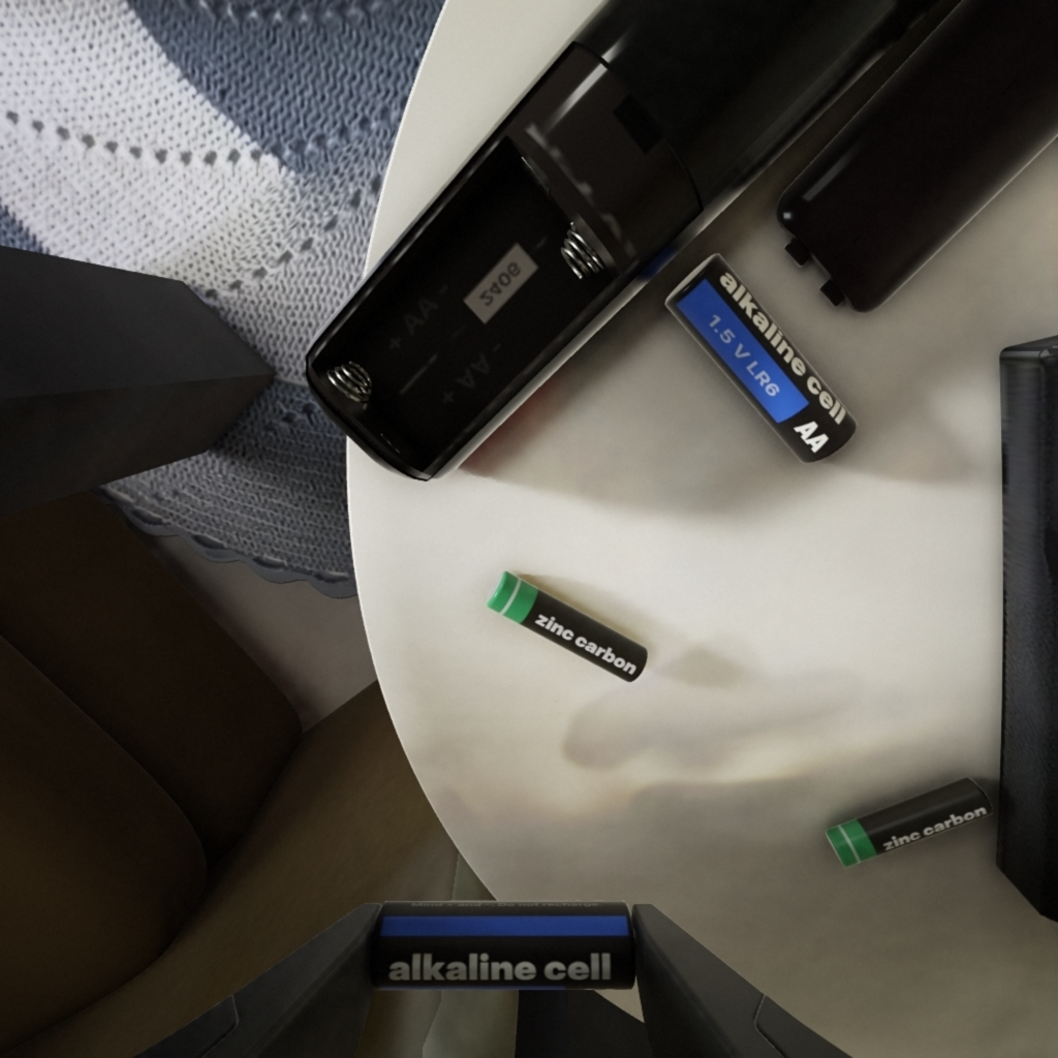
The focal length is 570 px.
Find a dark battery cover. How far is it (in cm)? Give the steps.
Pixel: (909, 145)
Endpoints: (878, 90), (993, 198)
Size in the image = √((993 − 878)² + (198 − 90)²) = 158 px
True size ≈ 3.3 cm
Depth = focal length × true size / size in the image = 570 × 3.3 / 158 = 11.9 cm
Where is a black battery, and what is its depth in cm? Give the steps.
Pixel: (577, 946)
Endpoints: (371, 945), (637, 945)
Size in the image = 637 − 371 = 266 px
True size ≈ 4.9 cm
Depth = focal length × true size / size in the image = 570 × 4.9 / 266 = 10.5 cm
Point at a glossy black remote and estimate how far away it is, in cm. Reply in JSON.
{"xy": [415, 361], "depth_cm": 11.9}
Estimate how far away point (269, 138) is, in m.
0.613
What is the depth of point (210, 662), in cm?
71.7
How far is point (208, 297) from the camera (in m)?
0.664
